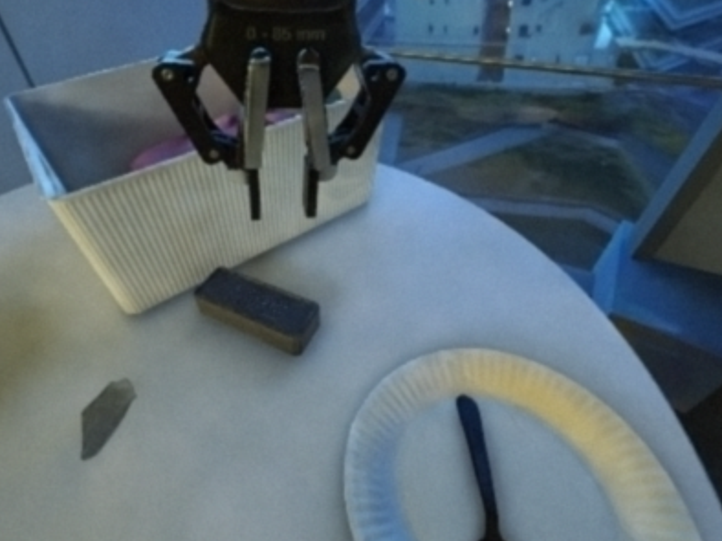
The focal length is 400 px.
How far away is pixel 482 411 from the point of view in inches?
13.96

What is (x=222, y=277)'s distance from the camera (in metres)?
0.405

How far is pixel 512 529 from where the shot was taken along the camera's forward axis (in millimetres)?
297

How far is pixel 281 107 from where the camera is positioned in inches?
8.45

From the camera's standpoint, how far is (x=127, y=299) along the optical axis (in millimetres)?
375

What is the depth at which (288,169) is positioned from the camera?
0.422 metres

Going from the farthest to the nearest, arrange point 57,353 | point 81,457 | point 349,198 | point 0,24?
point 0,24 → point 349,198 → point 57,353 → point 81,457

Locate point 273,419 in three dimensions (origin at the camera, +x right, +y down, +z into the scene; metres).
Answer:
(-0.080, 0.125, 0.335)

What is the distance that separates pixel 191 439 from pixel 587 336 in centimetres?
37.6

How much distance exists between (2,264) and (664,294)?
1903 millimetres

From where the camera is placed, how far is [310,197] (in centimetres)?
25.7

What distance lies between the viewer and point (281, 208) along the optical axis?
0.451 m

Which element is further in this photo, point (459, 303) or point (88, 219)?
point (459, 303)

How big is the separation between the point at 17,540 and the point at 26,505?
0.022 metres

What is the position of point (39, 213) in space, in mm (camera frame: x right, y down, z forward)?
(-476, -84, 507)

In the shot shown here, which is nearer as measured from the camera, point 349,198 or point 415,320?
point 415,320
